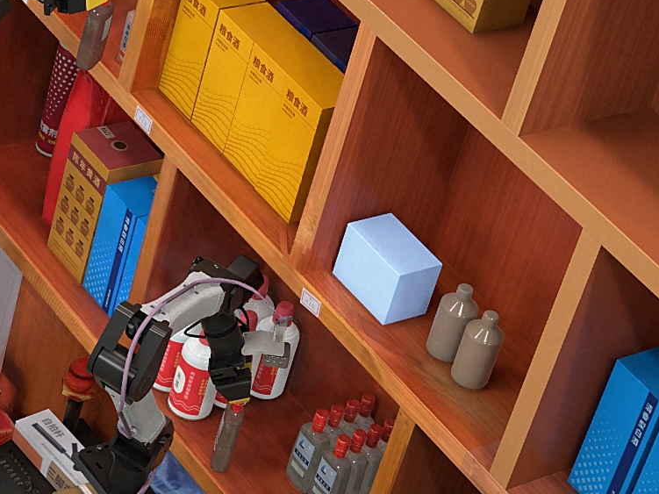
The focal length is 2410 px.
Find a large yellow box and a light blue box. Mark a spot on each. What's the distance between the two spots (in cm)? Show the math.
Large yellow box: at (269, 78), depth ≈ 382.1 cm
Light blue box: at (404, 284), depth ≈ 366.3 cm
Difference across the image ≈ 38.3 cm
Depth difference = 382.1 - 366.3 = 15.8 cm
Straight-line distance = sqrt(difference across the image^2 + depth difference^2) = sqrt(38.3^2 + 15.8^2) = 41.4 cm
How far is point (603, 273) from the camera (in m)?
3.257
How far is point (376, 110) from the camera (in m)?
3.609
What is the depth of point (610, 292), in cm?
330.0
